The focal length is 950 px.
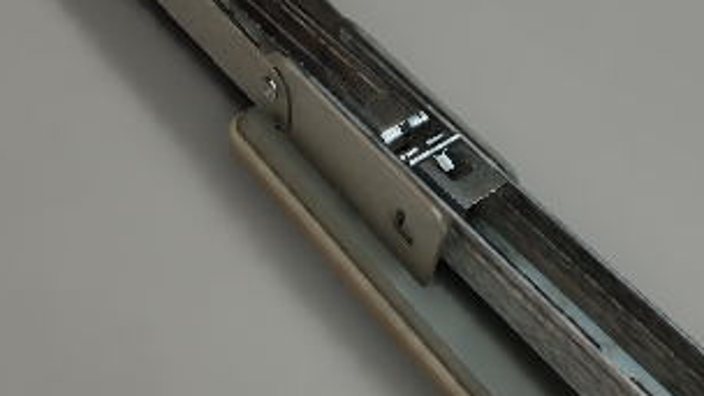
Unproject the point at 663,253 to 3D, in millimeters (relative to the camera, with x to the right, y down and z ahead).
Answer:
(68, 12, 215)

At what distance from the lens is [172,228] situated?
204 mm

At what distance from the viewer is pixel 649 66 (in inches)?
9.76

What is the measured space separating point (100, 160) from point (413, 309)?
79mm

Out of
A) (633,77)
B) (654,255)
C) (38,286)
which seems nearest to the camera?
(38,286)

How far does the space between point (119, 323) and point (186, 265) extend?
0.019 meters

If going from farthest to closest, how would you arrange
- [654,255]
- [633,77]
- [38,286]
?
[633,77]
[654,255]
[38,286]

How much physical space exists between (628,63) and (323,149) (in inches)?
3.69

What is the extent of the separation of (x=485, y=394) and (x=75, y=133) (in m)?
0.108

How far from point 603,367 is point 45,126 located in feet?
0.436

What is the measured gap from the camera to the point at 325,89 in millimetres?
191

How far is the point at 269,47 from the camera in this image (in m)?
0.212

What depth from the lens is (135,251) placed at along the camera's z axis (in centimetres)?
20.0

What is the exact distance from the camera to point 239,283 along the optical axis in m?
0.198

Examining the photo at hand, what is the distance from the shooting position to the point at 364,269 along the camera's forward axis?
194mm

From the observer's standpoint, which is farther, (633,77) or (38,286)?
(633,77)

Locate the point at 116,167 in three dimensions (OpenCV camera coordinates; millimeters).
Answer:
(-53, -7, 211)

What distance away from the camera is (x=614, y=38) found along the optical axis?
0.252m

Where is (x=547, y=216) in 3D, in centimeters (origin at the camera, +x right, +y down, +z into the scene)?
(3.5, 0.3, 17.6)

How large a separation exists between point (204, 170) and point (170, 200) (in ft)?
0.037

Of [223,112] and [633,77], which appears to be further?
[633,77]

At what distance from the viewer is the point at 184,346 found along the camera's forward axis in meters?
0.189
